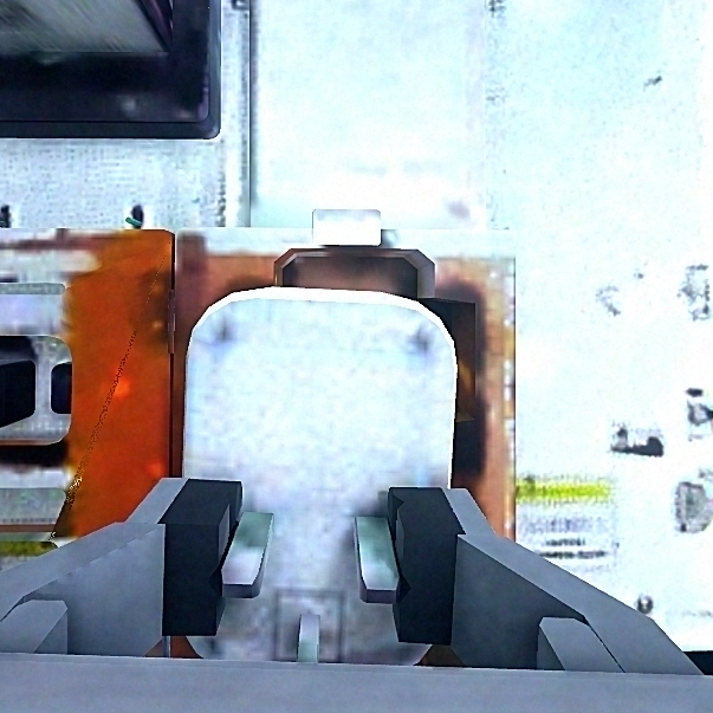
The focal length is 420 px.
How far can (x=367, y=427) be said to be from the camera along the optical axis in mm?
86

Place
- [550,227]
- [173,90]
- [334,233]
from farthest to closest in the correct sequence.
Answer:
[550,227]
[173,90]
[334,233]

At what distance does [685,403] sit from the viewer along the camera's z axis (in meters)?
0.24

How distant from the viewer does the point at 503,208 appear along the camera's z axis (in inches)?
8.70

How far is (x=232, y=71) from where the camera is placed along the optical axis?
199 mm

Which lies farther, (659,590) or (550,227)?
(659,590)

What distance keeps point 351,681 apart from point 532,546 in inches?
9.55

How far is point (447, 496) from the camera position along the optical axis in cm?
8.2

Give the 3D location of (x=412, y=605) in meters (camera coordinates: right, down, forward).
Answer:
(0.008, 0.037, 0.073)

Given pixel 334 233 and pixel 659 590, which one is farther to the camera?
pixel 659 590

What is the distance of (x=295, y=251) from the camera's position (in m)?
0.16

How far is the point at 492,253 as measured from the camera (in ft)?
0.52

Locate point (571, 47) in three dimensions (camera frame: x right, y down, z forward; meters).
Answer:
(0.116, -0.170, 0.211)

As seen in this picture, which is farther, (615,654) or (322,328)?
(322,328)

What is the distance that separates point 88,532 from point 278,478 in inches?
4.94

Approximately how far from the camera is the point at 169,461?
166 mm

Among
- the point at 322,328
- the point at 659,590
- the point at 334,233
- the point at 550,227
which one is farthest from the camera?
the point at 659,590

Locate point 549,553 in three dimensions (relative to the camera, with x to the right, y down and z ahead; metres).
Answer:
(0.100, 0.099, 0.250)

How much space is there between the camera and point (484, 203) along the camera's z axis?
20.7 cm

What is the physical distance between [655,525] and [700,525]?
24 millimetres

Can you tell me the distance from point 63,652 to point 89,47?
23.2 cm

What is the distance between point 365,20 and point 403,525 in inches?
8.99

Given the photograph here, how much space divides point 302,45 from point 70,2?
0.10 metres
